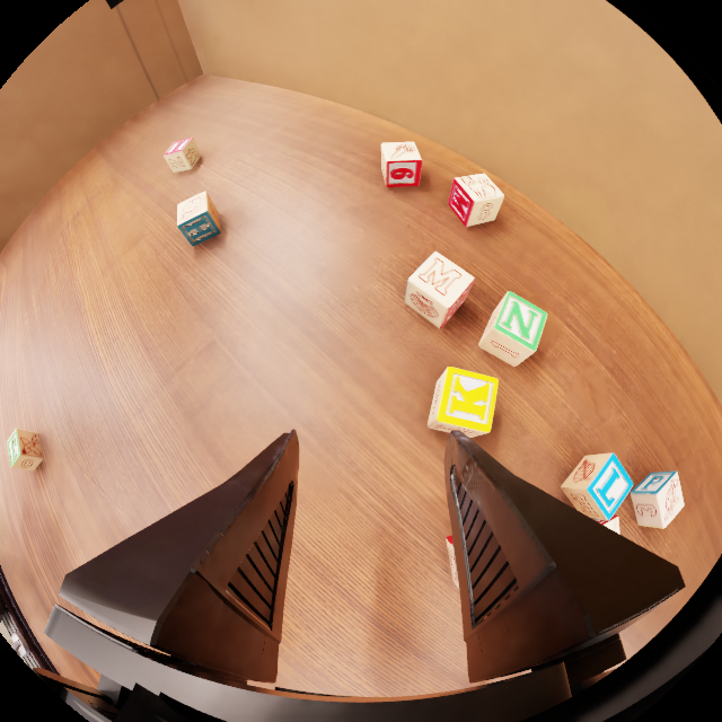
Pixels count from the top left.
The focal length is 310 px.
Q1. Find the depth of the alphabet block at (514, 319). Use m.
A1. 0.165 m.

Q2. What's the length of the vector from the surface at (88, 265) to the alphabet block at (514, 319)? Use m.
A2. 0.412 m.

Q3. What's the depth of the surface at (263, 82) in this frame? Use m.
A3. 0.347 m.

